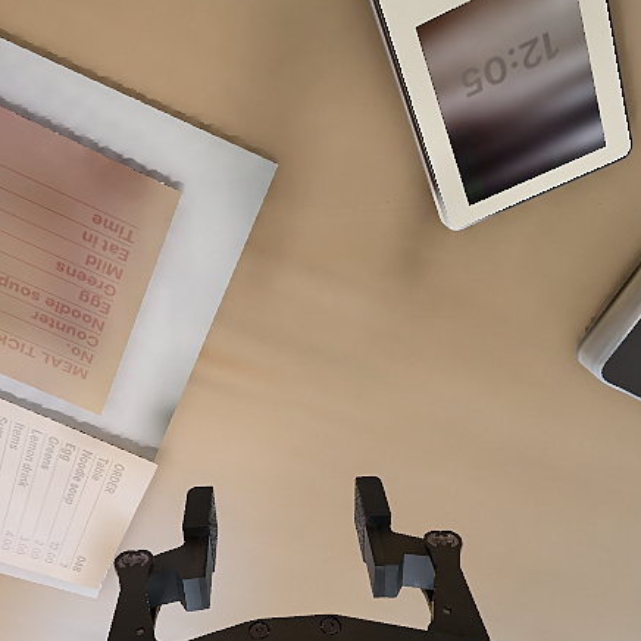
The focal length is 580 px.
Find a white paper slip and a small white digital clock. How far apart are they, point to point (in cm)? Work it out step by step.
White paper slip: pixel (66, 505), depth ≈ 24.0 cm
Small white digital clock: pixel (503, 33), depth ≈ 17.1 cm
Offset across the image ≈ 21.9 cm
Depth offset = 24.0 − 17.1 = 6.9 cm
Total distance = √(offset across the image² + depth offset²) = √(21.9² + 6.9²) = 23.0 cm
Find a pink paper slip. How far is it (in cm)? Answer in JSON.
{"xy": [43, 250], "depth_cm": 19.5}
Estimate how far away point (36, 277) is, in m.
0.20
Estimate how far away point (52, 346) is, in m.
0.21
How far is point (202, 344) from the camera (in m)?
0.21
